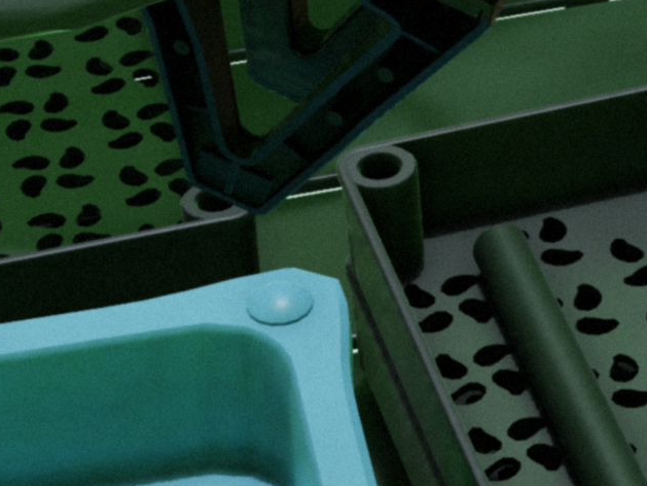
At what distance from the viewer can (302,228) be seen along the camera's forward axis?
2.817 ft

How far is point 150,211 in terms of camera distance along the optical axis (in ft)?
2.804

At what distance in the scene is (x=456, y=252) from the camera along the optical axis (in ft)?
2.588

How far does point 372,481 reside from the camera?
0.659 meters

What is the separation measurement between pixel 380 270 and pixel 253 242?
7.3 centimetres

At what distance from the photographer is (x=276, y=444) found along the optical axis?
70.5 centimetres

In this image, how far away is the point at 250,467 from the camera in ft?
2.332

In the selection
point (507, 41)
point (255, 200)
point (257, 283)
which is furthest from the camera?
point (507, 41)

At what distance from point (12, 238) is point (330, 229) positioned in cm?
7.3

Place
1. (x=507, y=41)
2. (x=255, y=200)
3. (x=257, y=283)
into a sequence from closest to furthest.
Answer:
(x=255, y=200) < (x=257, y=283) < (x=507, y=41)

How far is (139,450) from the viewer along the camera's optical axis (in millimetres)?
710

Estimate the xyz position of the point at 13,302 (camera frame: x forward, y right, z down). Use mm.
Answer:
(809, -68, 13)

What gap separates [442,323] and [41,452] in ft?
0.442

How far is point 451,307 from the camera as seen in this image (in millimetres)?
774

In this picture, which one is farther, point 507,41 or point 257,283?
point 507,41

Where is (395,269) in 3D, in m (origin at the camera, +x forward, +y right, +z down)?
(0.783, 0.015, 0.006)

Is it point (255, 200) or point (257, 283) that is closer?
point (255, 200)

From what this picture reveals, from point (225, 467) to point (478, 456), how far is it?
0.182 feet

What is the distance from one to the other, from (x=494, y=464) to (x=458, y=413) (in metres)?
0.027

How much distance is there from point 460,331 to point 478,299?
0.011 meters

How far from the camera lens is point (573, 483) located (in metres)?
0.727

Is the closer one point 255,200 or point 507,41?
point 255,200

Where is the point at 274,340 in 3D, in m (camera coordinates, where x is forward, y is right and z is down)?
(0.692, -0.009, 0.018)
